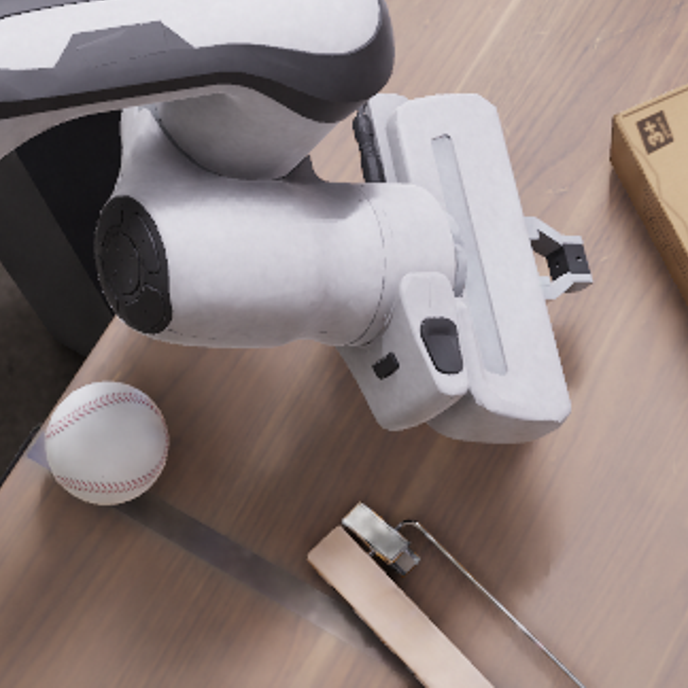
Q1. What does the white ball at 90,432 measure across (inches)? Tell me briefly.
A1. The breadth of the white ball at 90,432 is about 2.8 inches.

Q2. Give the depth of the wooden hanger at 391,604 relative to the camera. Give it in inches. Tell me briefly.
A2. The wooden hanger at 391,604 appears at a camera distance of 45.2 inches.

